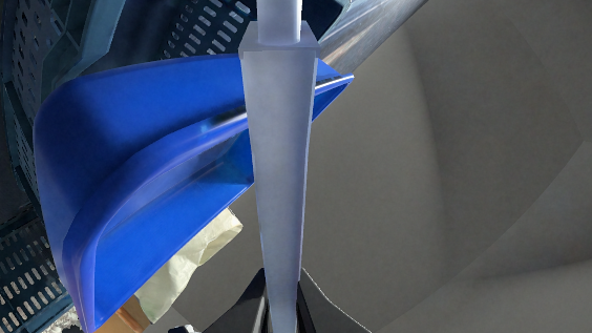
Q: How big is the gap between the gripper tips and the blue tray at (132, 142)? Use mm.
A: Distance is 84 mm.
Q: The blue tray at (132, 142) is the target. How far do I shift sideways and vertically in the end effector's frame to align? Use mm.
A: It's 59 mm to the left and 58 mm up in the gripper's frame.
